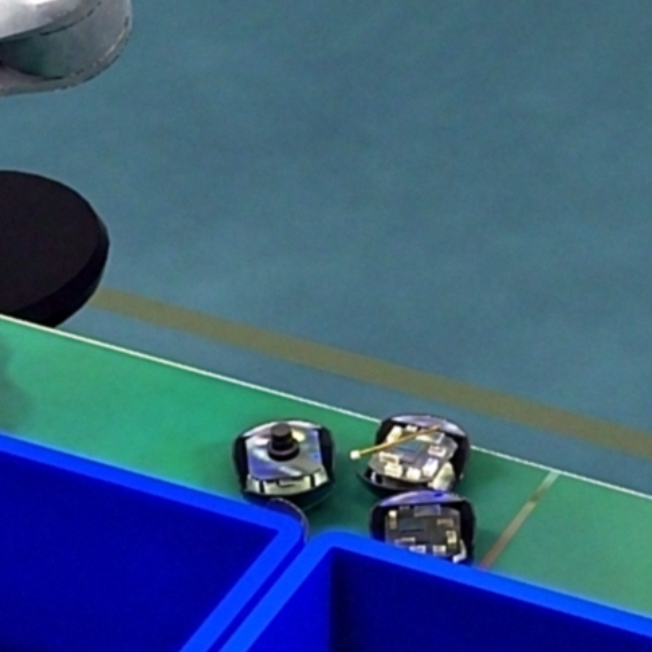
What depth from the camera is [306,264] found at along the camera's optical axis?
3.527 metres

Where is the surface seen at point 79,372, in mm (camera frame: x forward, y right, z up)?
(2015, -176, -33)

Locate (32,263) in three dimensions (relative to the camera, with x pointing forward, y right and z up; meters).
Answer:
(2.630, -0.274, 0.058)

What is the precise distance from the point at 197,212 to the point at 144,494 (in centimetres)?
234.9

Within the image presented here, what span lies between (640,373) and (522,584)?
2.069 m

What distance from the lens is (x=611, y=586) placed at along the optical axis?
5.823 ft

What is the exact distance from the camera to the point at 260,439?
1874 mm

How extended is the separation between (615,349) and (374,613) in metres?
2.078

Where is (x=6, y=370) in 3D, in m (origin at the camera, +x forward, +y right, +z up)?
(2.024, -0.230, -0.032)

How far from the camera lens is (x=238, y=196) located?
12.046 ft

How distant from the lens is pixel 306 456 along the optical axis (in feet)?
6.084

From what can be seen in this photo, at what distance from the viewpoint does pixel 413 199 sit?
363.1cm

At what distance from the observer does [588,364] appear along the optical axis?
3.306 metres

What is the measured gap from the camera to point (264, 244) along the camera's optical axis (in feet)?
11.722

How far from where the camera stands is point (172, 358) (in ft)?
11.108
